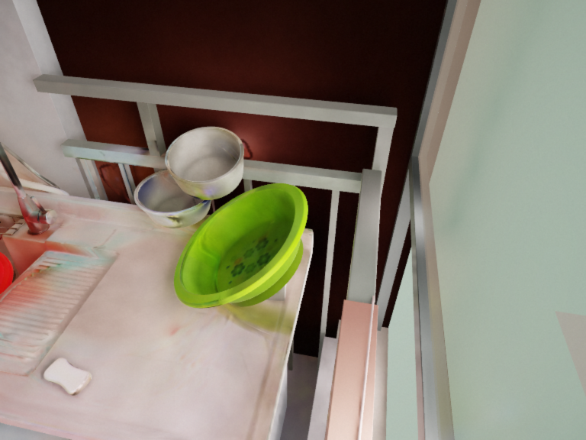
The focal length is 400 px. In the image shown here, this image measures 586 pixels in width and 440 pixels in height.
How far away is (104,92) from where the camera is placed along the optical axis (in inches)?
41.06

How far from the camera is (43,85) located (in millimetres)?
1065

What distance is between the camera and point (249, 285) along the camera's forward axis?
77.9cm

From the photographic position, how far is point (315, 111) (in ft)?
3.152

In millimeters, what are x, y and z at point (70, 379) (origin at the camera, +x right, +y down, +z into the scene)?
(-445, 319, 804)

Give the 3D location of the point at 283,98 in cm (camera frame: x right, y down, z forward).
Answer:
(-2.4, -30.0, 99.1)

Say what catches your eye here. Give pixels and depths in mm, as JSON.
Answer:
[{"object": "white bar soap", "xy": [53, 373], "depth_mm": 810}, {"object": "white bowl", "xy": [209, 154], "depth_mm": 1139}, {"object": "green plastic basin", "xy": [233, 263], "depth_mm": 1004}, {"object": "sink tap", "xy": [33, 222], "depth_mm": 1146}]

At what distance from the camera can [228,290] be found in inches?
31.47

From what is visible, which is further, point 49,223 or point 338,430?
point 49,223

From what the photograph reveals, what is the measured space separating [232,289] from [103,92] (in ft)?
2.127

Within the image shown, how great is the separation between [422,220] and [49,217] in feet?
3.293

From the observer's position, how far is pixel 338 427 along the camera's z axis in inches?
21.33

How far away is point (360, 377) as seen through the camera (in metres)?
0.596

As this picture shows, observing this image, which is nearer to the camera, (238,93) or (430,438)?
(430,438)

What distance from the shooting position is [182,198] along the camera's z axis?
118.4cm

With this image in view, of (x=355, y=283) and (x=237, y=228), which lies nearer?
(x=355, y=283)

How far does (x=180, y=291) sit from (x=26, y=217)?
0.583 meters
